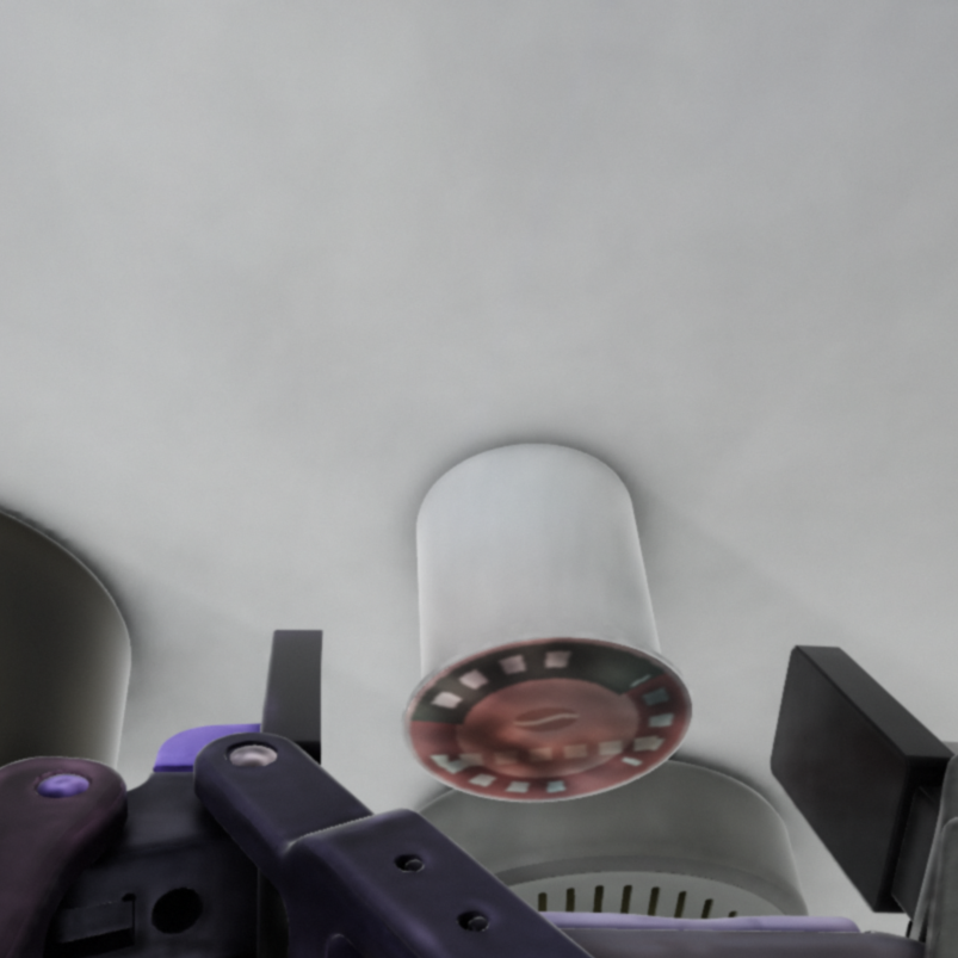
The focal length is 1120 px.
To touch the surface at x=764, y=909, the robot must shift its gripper 6.8 cm to the right, 8.9 cm down and 6.2 cm forward.
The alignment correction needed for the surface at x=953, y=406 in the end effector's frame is 7.2 cm to the right and 3.7 cm up.
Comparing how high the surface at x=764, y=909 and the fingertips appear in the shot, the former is lower.
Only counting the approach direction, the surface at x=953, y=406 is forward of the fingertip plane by 2.6 cm.
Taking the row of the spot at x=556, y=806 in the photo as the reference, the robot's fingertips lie above it.
